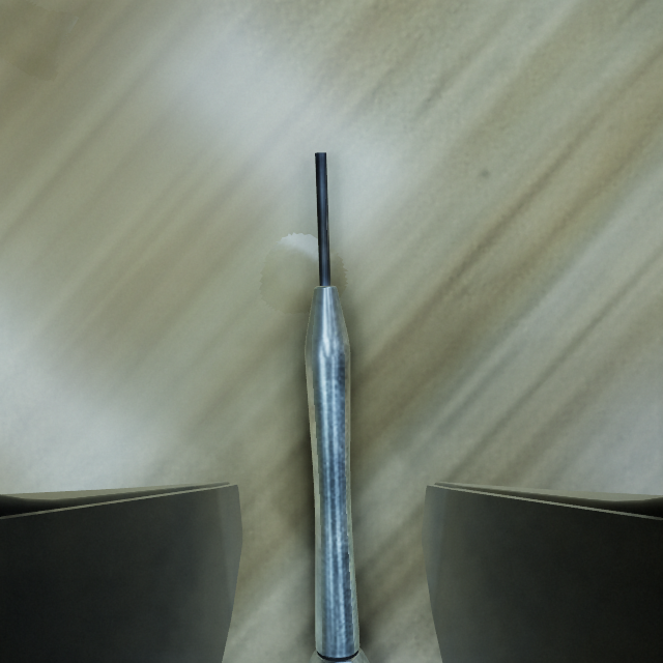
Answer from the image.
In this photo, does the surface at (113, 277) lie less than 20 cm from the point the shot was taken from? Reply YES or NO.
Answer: YES
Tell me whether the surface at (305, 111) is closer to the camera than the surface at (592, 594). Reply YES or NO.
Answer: NO
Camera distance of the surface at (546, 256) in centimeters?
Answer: 11.5
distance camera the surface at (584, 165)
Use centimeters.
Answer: 11.4
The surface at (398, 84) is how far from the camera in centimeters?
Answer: 11.4
